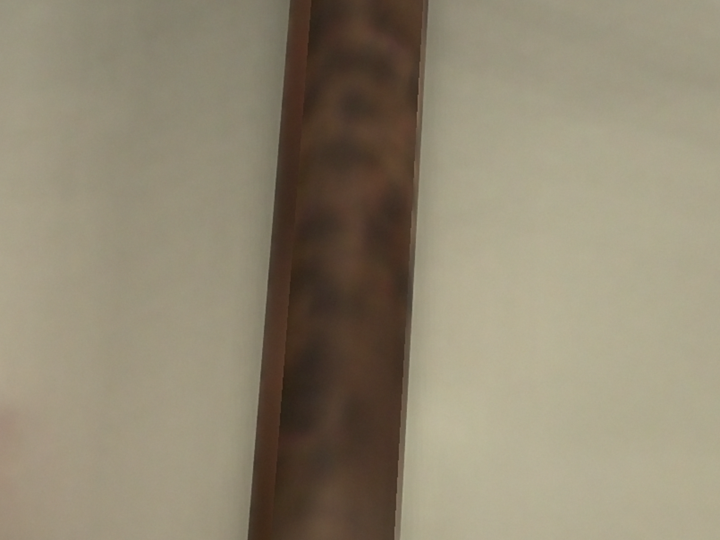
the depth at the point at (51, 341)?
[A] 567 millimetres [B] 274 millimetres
[A] 567 millimetres
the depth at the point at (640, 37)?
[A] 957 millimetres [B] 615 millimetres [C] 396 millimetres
[B] 615 millimetres
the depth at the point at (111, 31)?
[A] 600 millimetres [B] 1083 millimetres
[A] 600 millimetres
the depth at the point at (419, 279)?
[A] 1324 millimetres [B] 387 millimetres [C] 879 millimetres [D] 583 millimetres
[D] 583 millimetres
